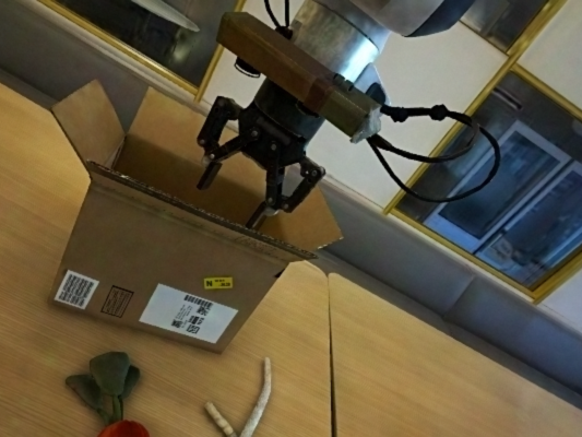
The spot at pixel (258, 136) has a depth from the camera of 14.1 inches.
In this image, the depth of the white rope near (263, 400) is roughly 25.3 inches.
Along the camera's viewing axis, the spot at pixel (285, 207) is 14.6 inches out.
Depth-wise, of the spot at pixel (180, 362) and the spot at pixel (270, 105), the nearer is the spot at pixel (270, 105).
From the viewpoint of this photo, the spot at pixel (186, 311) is 24.4 inches away.
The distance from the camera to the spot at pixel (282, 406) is 26.7 inches.
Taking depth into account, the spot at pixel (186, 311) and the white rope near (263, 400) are 8.6 inches apart.
